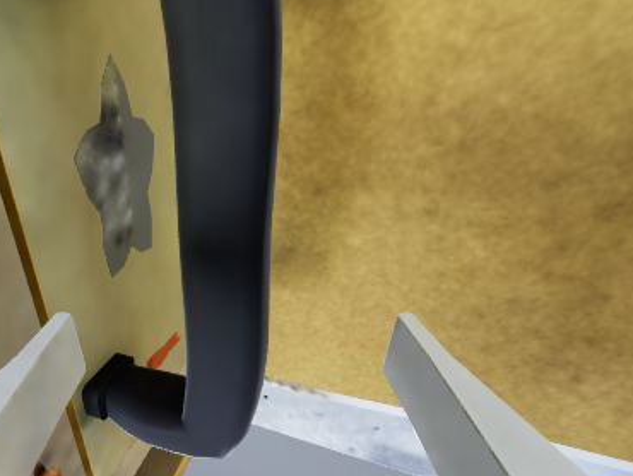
camera-to-spot at [329, 52] distance	9.5 inches
depth reading for the spot at [70, 24]	4.8 inches
the spot at [86, 392] distance from viewpoint	5.9 inches
distance camera to the spot at [57, 230]	4.9 inches
estimated depth of the spot at [141, 81]	6.7 inches
depth reading for the spot at [556, 2]	8.9 inches
the spot at [486, 345] distance from viewpoint	12.5 inches
straight-line distance the spot at [556, 2] to the spot at [57, 230]	10.6 inches
